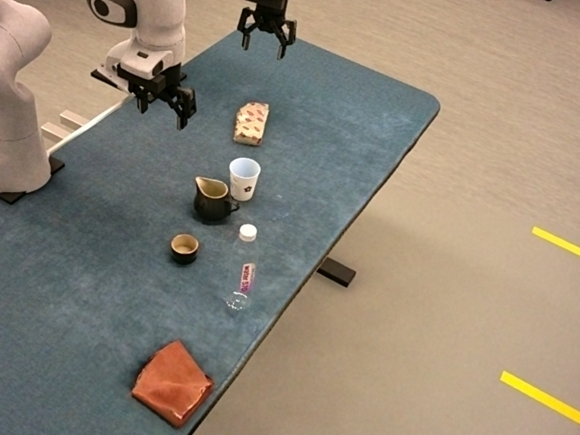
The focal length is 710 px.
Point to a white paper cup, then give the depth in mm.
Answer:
(239, 168), 1716 mm

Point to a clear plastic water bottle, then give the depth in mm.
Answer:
(240,256), 1361 mm

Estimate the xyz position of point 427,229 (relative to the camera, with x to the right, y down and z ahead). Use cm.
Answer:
(54.8, 4.9, 283.1)

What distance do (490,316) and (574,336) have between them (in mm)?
310

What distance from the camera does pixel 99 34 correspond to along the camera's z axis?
3487mm

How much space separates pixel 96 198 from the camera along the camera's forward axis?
1.65m

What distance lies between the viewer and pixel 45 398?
127.8 centimetres

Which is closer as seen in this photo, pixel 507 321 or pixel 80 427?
pixel 80 427

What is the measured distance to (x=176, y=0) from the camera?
1.24 meters

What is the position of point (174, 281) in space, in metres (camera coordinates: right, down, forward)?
(-0.243, 0.135, 1.508)

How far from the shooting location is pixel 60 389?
1.29 meters

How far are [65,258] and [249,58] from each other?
935 mm

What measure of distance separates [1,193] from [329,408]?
116.1 centimetres

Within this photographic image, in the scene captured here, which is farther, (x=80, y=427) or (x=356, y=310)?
(x=356, y=310)

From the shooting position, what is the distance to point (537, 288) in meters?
2.69

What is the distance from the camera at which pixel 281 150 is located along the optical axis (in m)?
1.87

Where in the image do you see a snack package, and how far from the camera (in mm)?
(247,123), 1890 mm

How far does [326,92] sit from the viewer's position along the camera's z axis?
209.3cm

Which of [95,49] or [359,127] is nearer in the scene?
[359,127]

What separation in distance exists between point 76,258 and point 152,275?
0.17 meters

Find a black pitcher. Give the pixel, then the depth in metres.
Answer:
(208, 198), 1.604 metres
